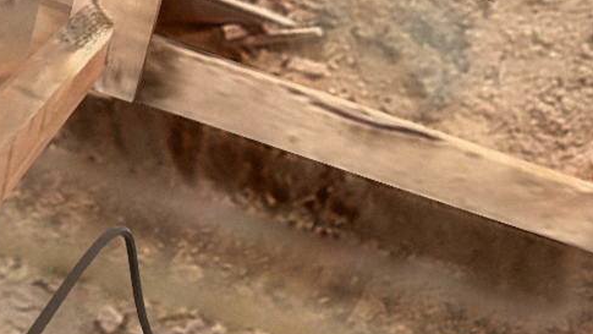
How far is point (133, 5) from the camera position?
2.635ft

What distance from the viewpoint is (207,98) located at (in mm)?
853

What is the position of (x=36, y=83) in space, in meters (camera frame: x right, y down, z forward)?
(-0.154, -0.049, 0.636)

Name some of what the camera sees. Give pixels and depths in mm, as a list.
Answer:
- black power cord [108, 237]: 802 mm

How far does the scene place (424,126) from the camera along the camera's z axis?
869mm

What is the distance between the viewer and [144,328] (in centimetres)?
95.9

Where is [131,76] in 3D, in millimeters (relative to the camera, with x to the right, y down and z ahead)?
(-128, -70, 825)

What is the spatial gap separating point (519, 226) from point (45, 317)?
411 millimetres

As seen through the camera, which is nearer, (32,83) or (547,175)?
(32,83)

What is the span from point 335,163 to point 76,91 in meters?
0.25

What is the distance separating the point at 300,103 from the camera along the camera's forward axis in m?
0.85

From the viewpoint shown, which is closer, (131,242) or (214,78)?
(214,78)

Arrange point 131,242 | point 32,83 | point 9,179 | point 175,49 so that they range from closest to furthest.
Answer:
point 9,179, point 32,83, point 175,49, point 131,242

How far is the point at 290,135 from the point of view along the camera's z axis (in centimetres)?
86.0

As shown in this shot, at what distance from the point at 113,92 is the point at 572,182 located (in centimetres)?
38.1

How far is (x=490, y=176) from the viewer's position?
0.86 meters

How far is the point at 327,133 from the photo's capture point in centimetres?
85.7

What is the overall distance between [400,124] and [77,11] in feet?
0.88
